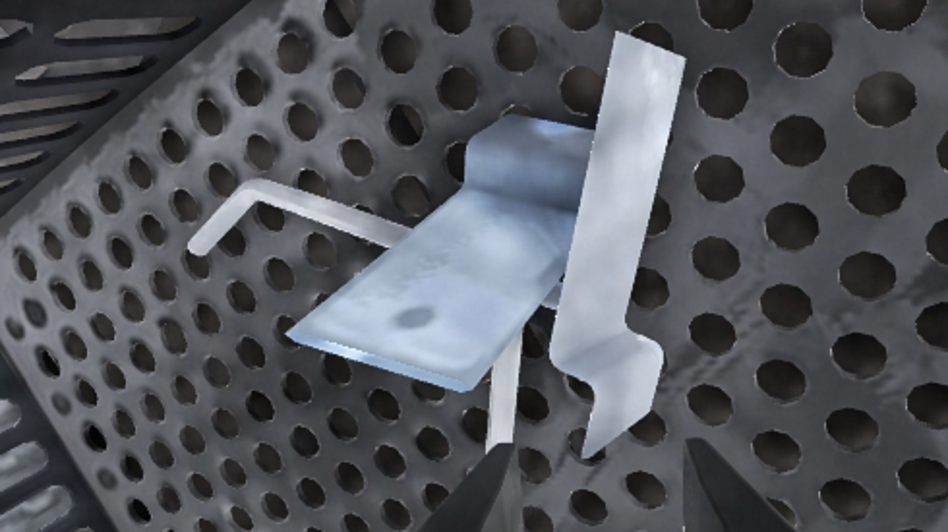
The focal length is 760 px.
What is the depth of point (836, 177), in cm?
12.4
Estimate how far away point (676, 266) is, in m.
0.138
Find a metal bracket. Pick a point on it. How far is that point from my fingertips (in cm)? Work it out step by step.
Where the fingertips would meet: pixel (601, 474), depth ≈ 11.1 cm
Metal bracket: pixel (633, 118), depth ≈ 11.2 cm
Forward = object depth - fingertip depth = 11.2 - 11.1 = 0.1 cm
Right of the fingertips ≈ 0.5 cm
Down from the fingertips ≈ -5.2 cm
Distance = √(forward² + right² + down²) = √(0.1² + 0.5² + (-5.2)²) = 5.2 cm
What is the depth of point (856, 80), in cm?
11.9
